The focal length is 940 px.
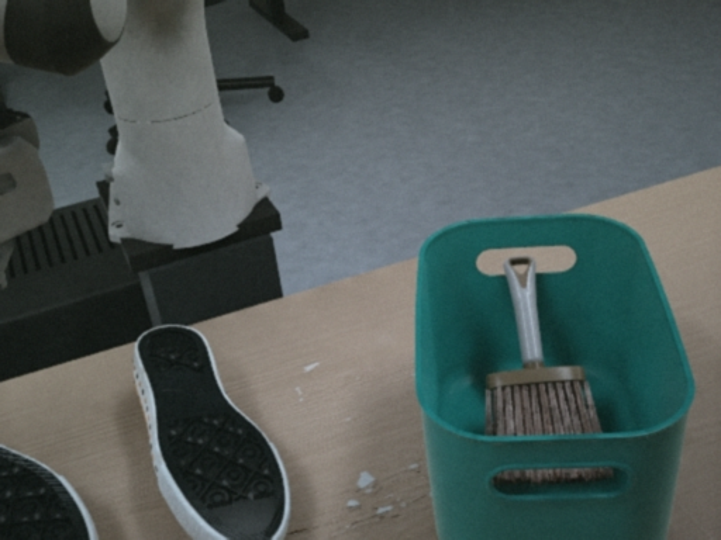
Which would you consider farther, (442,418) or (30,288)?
(30,288)

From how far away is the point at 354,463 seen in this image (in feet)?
2.400

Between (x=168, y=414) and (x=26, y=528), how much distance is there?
0.125 m

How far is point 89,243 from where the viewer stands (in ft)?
4.102

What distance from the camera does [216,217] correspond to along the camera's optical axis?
3.313ft

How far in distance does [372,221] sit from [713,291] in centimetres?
168.9

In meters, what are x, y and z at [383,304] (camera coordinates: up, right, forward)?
(-0.033, 0.022, 0.907)

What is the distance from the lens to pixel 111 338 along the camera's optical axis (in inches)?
46.68

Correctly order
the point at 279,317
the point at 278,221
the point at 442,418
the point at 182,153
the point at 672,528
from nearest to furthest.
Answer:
1. the point at 672,528
2. the point at 442,418
3. the point at 279,317
4. the point at 182,153
5. the point at 278,221

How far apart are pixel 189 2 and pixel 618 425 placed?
0.543 metres

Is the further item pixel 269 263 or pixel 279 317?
pixel 269 263

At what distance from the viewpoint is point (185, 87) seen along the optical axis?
3.079 ft

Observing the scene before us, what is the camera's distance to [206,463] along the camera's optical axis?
26.44 inches

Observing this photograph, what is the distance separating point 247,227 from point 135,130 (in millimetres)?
160

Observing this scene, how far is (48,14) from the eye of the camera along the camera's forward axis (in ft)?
1.902

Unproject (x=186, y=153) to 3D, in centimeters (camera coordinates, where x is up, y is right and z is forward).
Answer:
(11.9, -17.9, 97.0)

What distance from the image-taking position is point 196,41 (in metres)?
0.930
